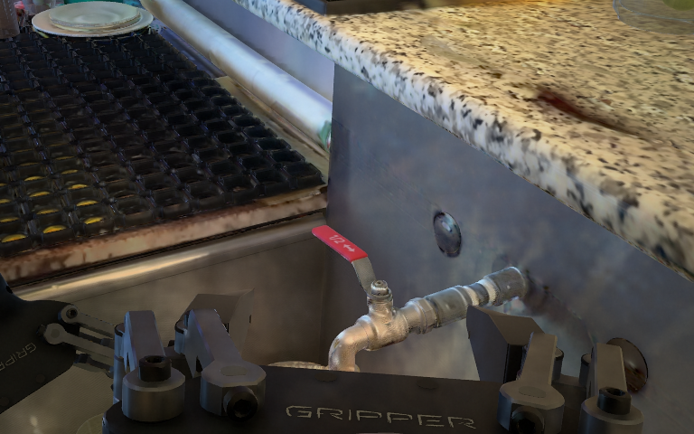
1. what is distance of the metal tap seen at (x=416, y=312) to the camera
51.3 centimetres.
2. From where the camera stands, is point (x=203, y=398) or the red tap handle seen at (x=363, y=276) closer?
Point (x=203, y=398).
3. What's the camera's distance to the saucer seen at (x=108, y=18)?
129.9 centimetres.
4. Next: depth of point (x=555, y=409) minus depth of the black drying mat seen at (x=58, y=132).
-77.2 centimetres.
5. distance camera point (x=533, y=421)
11.5 centimetres.
